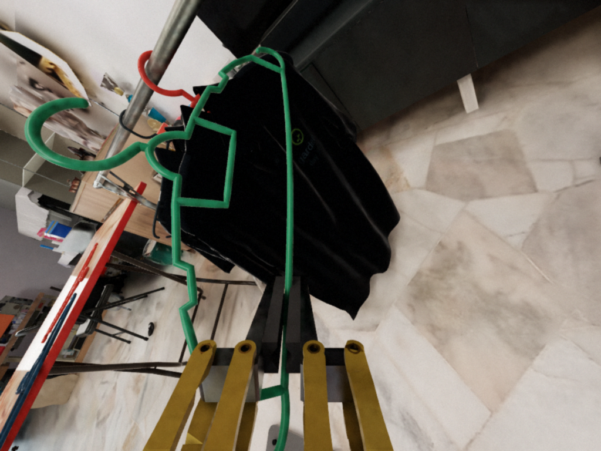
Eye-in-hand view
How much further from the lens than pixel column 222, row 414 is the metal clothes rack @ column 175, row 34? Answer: Approximately 20.1 centimeters
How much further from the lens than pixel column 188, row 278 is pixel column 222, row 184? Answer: Approximately 27.2 centimeters
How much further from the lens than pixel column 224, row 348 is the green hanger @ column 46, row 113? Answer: Approximately 3.2 centimeters
